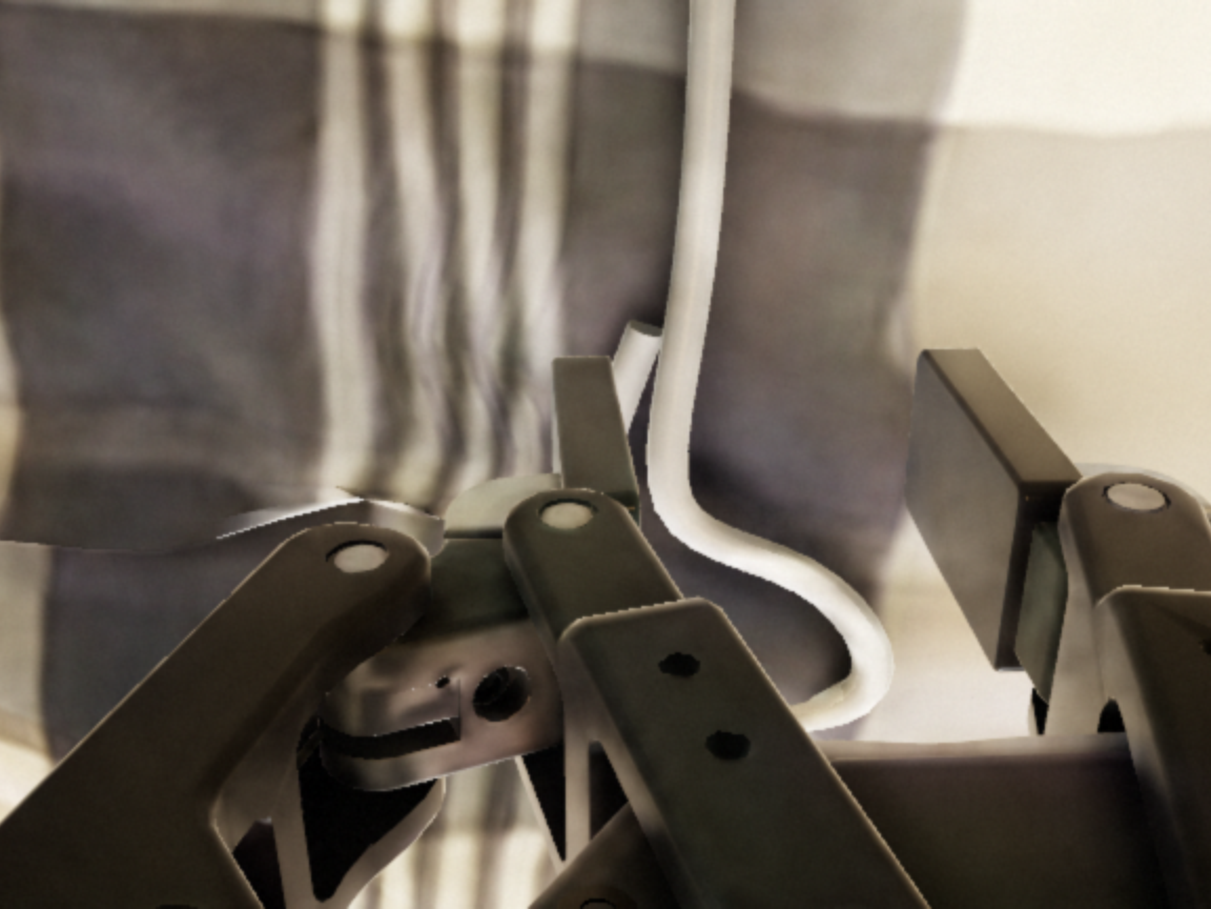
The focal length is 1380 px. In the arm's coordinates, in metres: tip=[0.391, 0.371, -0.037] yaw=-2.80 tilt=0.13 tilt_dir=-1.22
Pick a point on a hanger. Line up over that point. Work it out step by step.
Hanger: at (709, 51)
Where the gripper would land: (707, 324)
Gap right in the picture ~ -0.001 m
Gap up in the picture ~ 0.042 m
Picture right, in the arm's axes = (cos(yaw), sin(yaw)) = (cos(-2.80), sin(-2.80)) = (-0.942, -0.335)
Picture up, in the arm's axes = (-sin(yaw), cos(yaw)) = (0.335, -0.942)
Move = gap right * picture right + gap up * picture up = -0.001 * (-0.942, -0.335) + 0.042 * (0.335, -0.942) = (0.015, -0.039) m
New position = tip + move = (0.391, 0.371) + (0.015, -0.039) = (0.406, 0.332) m
Length of the move = sqrt(0.015**2 + (-0.039)**2) = 0.042 m
Lined up already (within 0.02 m)? 0.042 >= 0.02, so no
